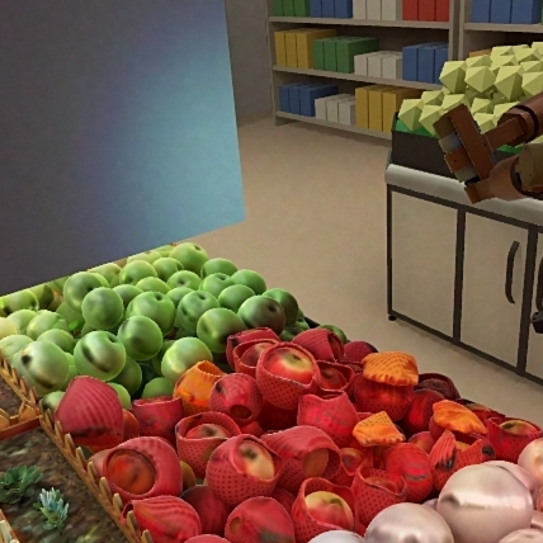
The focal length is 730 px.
Looking at this photo, what's the depth of the orange foam net near (x=395, y=372)?
A) 482 mm B) 106 mm C) 1029 mm D) 226 mm
-> C
What's the depth to the red wrapped fruit near (x=98, y=410)?
A) 910 mm B) 484 mm C) 1710 mm D) 3212 mm
-> A
closer to camera: point (x=292, y=314) or point (x=165, y=390)?
A) point (x=165, y=390) B) point (x=292, y=314)
-> A
